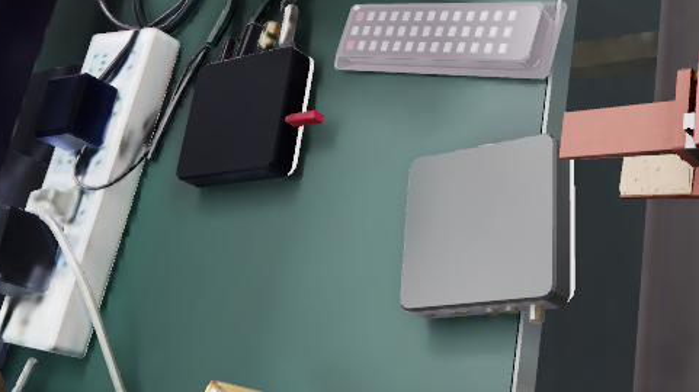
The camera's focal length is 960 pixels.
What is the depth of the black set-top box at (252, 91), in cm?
77.9
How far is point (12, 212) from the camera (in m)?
0.766
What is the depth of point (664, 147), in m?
0.430
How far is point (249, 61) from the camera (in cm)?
76.6
